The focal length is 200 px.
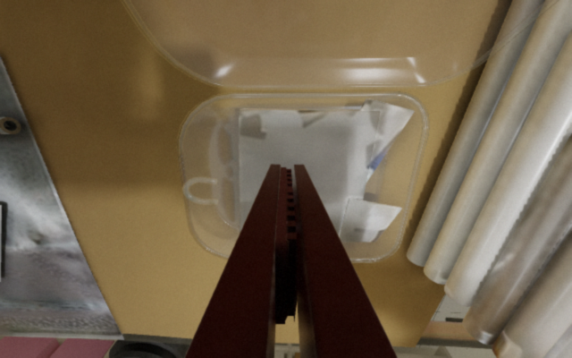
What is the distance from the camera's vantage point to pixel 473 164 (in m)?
0.11

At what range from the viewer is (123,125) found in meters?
0.12

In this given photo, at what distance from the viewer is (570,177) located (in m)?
0.08

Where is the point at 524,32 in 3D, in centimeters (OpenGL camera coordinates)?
(11.2, 6.9, -9.4)

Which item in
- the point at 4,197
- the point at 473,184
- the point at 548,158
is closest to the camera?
the point at 548,158

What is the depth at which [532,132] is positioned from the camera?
9.1cm

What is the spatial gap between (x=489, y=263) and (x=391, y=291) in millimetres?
90

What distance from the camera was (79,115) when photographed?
0.12 meters

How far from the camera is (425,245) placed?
5.56 inches

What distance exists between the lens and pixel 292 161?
116 mm

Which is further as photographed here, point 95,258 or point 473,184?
point 95,258

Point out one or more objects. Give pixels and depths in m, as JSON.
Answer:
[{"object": "long grey-brown tube", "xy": [549, 204], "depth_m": 0.089}]

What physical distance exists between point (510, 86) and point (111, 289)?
312 mm

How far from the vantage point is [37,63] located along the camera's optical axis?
0.11 m

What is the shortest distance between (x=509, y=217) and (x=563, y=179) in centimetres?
2.5

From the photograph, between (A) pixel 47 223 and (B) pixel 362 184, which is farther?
(A) pixel 47 223

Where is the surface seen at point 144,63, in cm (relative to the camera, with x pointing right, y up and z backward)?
(-7.9, 6.5, -11.2)
